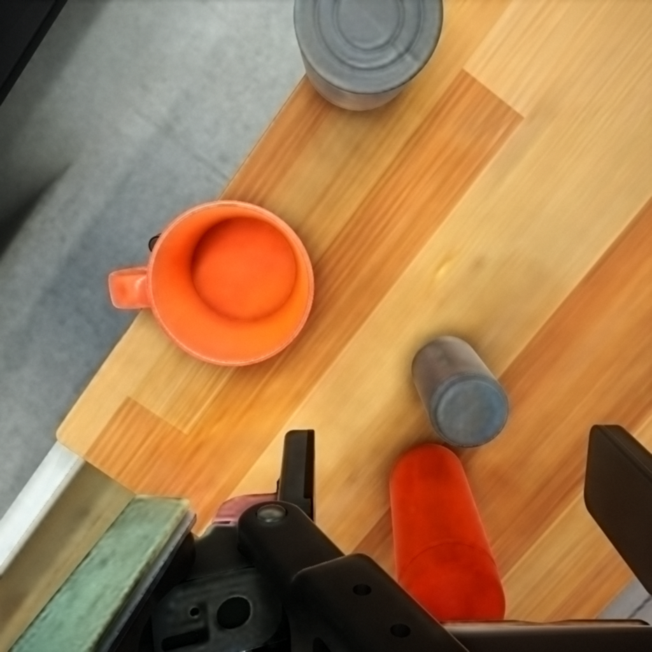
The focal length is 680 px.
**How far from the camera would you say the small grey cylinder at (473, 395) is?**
About 23.1 cm

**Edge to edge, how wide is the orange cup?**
About 5.8 cm

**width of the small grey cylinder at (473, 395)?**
About 2.8 cm

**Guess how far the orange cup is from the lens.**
About 27.5 cm

